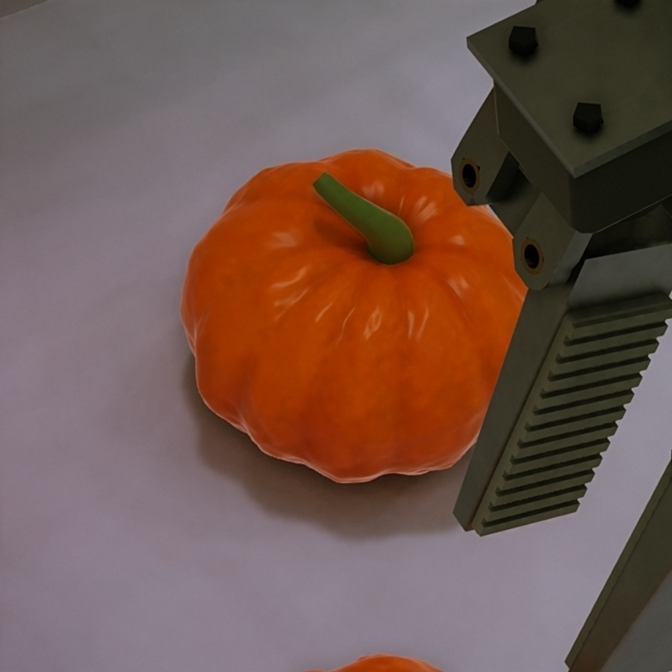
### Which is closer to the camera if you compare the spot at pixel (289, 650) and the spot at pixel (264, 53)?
The spot at pixel (289, 650)

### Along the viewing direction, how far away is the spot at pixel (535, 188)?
Around 35.3 centimetres

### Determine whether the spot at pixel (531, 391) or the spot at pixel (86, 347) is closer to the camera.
The spot at pixel (531, 391)

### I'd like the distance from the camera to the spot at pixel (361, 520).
Around 51.0 centimetres

